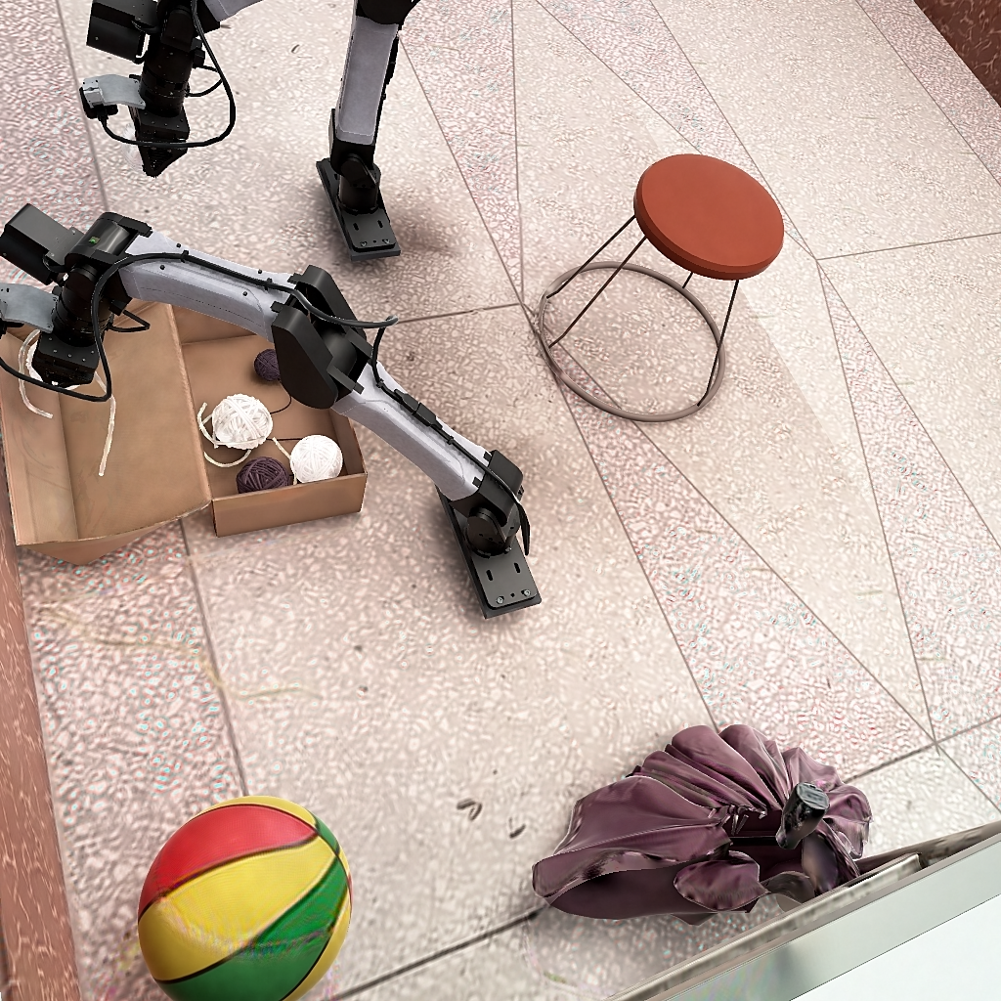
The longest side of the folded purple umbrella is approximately 15 inches.
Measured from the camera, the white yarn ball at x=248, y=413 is 46 inches away.
